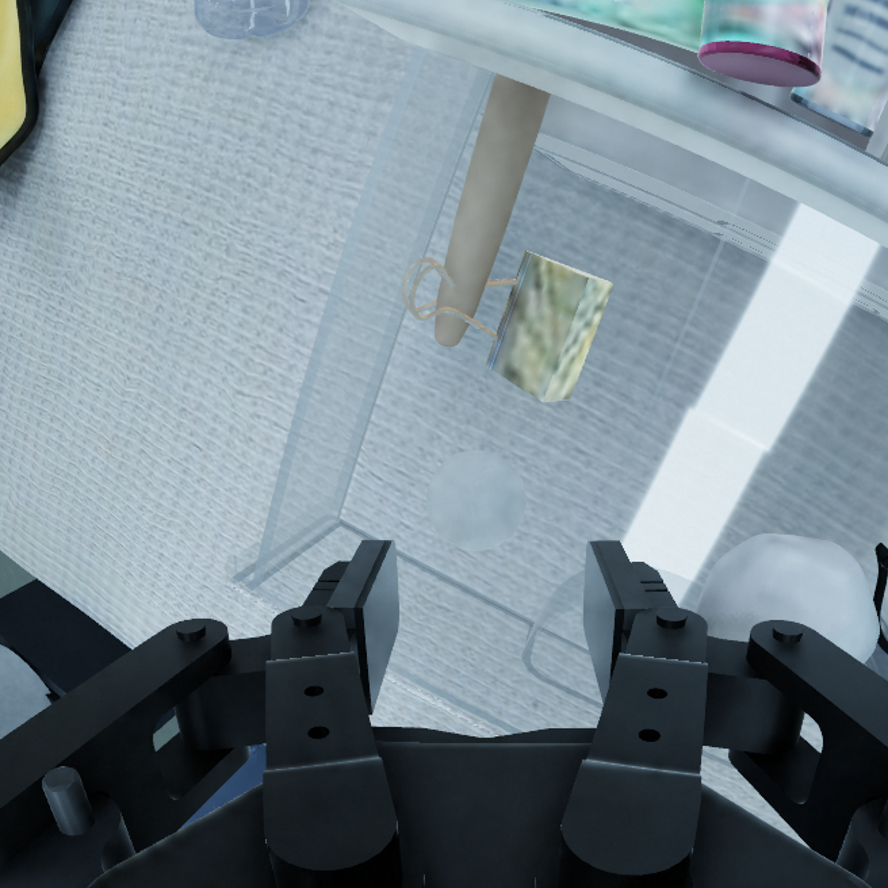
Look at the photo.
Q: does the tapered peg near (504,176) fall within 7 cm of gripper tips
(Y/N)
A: N
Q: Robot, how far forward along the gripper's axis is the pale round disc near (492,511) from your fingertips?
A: It's 1.8 cm.
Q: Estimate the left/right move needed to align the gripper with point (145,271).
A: 19.3 cm left or so.
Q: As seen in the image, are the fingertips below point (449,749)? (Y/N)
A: N.
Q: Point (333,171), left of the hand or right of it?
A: Easy: left.
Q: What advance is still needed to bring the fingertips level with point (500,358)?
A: Roughly 3.7 cm.
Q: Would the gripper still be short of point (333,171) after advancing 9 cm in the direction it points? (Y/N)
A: Y
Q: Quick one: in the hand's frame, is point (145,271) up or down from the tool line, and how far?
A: The gripper should go 8.0 cm up.
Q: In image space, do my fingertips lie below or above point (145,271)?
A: In the picture, the fingertips are below point (145,271).
